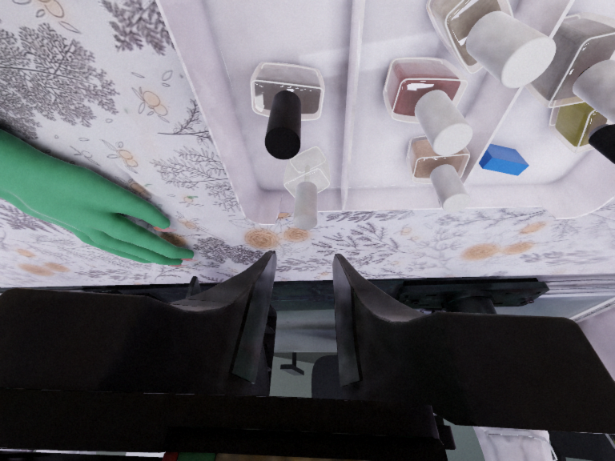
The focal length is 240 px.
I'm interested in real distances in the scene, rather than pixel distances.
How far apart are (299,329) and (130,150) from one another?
1.659 ft

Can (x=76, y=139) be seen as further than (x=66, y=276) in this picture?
No

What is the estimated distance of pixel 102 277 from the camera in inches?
14.72

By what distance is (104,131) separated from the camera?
0.180m

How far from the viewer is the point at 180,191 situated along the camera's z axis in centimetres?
22.6

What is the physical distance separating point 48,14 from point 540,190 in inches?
13.59

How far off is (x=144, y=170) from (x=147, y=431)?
0.761 feet

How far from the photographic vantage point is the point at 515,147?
0.179 meters

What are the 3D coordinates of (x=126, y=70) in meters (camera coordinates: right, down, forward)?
(-0.110, -0.097, 0.147)

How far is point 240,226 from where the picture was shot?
0.265m

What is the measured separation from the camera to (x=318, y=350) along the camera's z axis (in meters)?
0.768

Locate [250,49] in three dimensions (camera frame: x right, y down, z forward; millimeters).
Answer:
(-32, -101, 135)

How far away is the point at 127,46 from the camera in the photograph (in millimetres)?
138

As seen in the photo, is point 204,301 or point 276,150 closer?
point 204,301

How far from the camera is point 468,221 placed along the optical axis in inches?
9.81

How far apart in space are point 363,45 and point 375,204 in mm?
111

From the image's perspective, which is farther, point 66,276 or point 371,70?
point 66,276
